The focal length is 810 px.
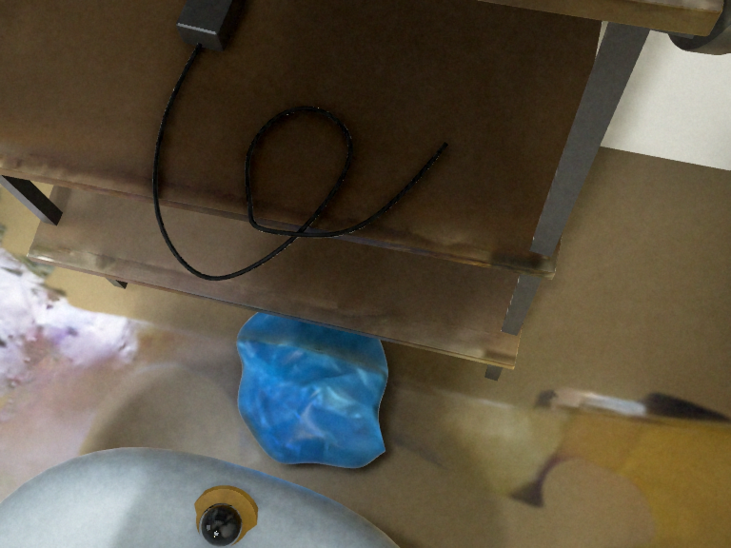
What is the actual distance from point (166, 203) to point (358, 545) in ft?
1.275

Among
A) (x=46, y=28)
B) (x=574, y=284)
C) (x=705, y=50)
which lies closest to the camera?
(x=705, y=50)

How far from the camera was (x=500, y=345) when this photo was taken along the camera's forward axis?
0.888 meters

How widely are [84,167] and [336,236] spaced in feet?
0.766

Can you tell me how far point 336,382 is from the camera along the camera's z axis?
3.406 ft

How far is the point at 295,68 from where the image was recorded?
0.732 metres

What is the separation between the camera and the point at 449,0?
74.5 centimetres

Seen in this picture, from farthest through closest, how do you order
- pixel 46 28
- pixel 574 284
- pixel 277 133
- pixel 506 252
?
pixel 574 284, pixel 46 28, pixel 277 133, pixel 506 252

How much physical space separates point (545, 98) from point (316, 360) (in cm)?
48.7

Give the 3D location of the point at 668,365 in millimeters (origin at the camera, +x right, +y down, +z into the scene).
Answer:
(412, 125, 1108)

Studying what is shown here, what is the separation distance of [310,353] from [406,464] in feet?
0.651

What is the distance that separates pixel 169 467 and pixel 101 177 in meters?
0.322

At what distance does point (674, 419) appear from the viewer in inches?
42.67

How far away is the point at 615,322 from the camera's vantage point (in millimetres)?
1132

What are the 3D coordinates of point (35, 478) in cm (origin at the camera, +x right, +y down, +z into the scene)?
(-35.4, 21.9, 87.4)

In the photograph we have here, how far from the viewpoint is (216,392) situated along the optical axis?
1.135m

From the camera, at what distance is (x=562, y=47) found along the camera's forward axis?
0.722m

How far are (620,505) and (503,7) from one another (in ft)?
2.158

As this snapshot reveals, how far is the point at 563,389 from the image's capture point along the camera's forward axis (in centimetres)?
110.6

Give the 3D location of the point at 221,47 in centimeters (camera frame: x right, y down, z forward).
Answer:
(-13.0, -20.4, 73.2)

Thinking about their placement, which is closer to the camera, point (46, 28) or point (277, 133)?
point (277, 133)

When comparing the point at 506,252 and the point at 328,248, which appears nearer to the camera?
the point at 506,252

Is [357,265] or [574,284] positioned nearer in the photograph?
[357,265]
